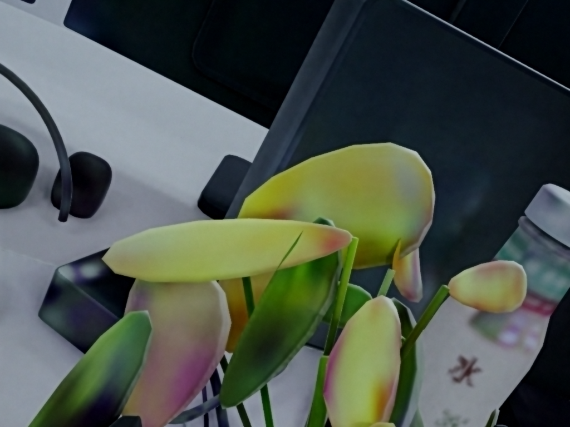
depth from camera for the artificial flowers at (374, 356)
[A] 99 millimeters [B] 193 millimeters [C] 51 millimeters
A
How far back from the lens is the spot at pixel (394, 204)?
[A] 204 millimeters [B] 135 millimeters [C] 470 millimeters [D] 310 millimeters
B
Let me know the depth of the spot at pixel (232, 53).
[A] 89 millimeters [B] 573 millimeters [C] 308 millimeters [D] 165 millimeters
B
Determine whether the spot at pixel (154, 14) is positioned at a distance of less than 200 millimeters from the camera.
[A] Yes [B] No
B
